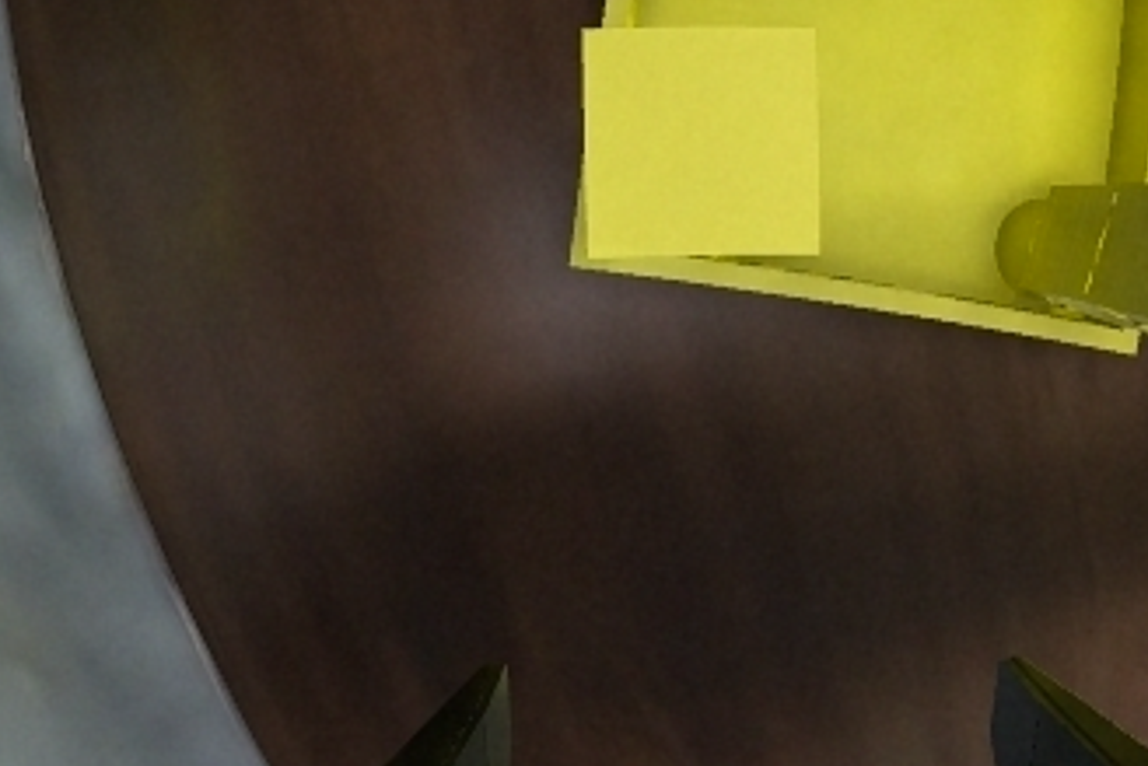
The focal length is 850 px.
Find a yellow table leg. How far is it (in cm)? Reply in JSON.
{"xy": [722, 96], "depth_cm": 10.2}
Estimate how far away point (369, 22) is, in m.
0.23
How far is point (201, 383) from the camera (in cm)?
25.0
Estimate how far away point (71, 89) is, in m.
0.23
